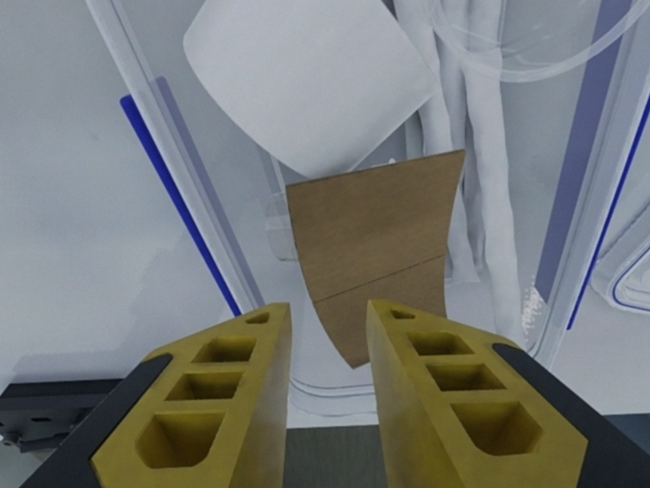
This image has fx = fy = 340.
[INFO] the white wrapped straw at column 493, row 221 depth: 132 mm
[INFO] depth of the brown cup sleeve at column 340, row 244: 117 mm
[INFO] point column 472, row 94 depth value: 122 mm
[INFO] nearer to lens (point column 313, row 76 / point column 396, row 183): point column 313, row 76
